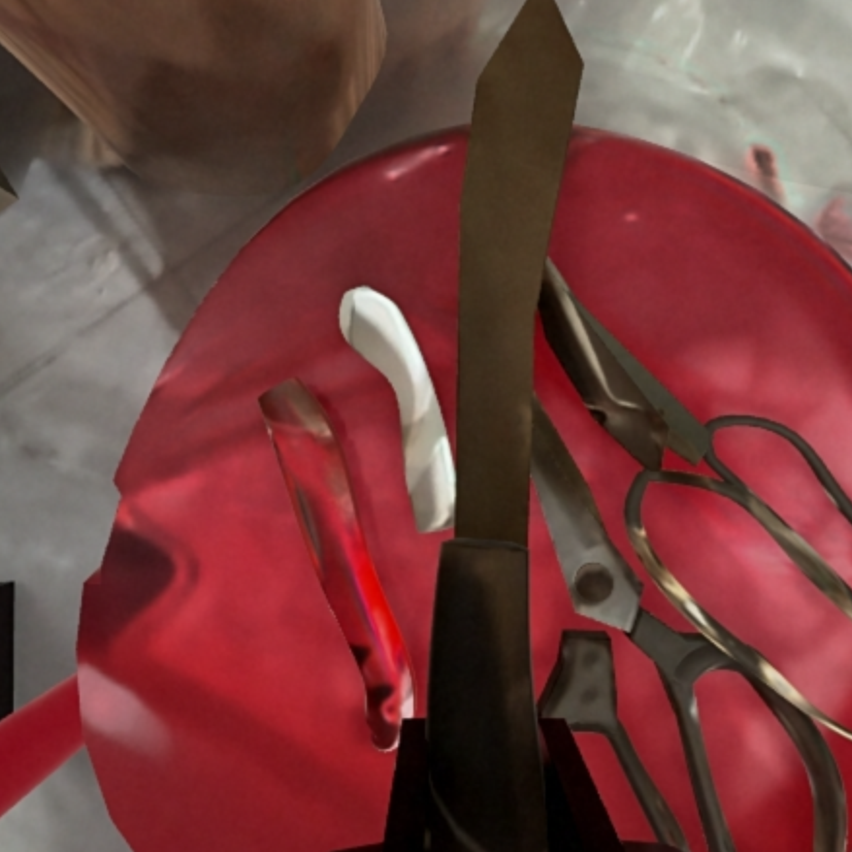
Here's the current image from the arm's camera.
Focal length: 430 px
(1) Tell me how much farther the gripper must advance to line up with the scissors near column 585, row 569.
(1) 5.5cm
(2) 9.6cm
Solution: (1) 5.5cm
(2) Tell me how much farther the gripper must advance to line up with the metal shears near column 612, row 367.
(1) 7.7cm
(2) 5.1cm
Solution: (2) 5.1cm
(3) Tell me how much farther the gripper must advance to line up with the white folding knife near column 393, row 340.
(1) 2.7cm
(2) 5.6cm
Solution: (2) 5.6cm
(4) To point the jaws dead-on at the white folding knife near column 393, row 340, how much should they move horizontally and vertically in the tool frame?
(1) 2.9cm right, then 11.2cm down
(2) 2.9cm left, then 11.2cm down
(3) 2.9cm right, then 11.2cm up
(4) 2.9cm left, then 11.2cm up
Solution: (4) 2.9cm left, then 11.2cm up
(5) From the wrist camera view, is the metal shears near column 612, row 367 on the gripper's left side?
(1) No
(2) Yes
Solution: (1) No
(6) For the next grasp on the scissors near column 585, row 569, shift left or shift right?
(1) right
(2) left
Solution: (1) right
